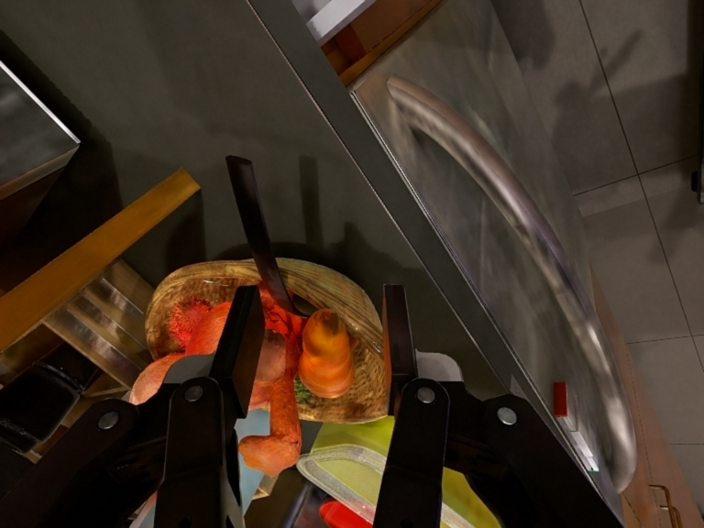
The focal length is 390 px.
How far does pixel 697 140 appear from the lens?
34.76 inches

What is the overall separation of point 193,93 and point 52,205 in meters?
0.234

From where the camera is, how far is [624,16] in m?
0.792

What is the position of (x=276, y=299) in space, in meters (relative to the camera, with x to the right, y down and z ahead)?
(-0.045, 0.021, 0.232)

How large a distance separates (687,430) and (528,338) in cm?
162.9

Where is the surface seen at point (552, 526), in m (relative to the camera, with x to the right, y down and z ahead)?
(0.039, 0.051, 0.076)

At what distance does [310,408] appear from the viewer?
0.337 metres

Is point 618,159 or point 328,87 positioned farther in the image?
point 618,159

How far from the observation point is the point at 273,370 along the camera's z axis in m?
0.189

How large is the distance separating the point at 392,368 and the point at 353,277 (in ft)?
0.617

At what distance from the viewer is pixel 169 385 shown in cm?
10.3

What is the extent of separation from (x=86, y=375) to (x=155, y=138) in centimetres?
23.4

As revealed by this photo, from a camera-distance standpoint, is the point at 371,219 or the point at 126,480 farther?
the point at 371,219

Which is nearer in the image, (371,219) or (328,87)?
(328,87)

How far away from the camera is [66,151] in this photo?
0.256 m

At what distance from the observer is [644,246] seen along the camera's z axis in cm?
107.6

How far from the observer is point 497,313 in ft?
1.090
